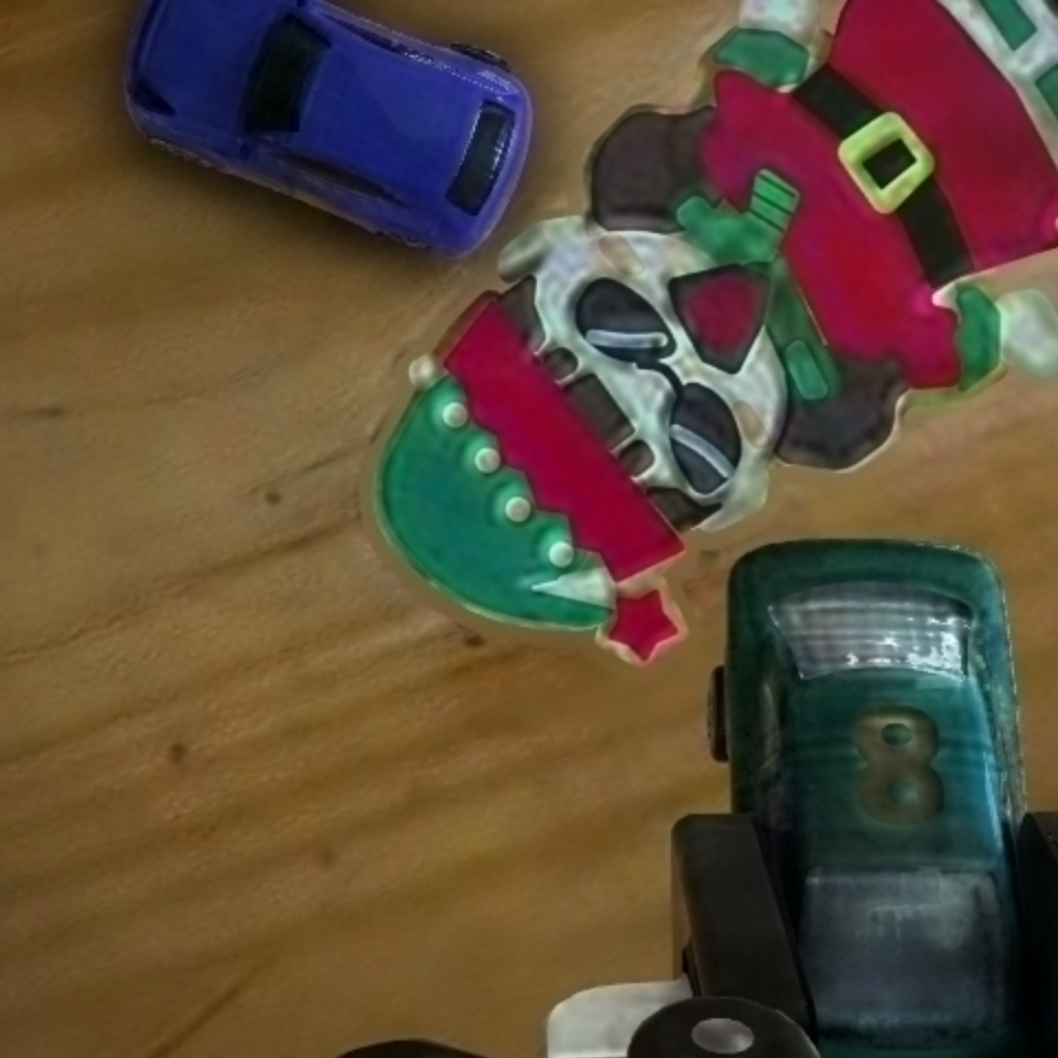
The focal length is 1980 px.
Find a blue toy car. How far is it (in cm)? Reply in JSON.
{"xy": [227, 69], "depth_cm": 32.9}
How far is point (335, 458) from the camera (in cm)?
35.1
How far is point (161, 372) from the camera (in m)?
0.349
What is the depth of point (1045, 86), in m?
0.354
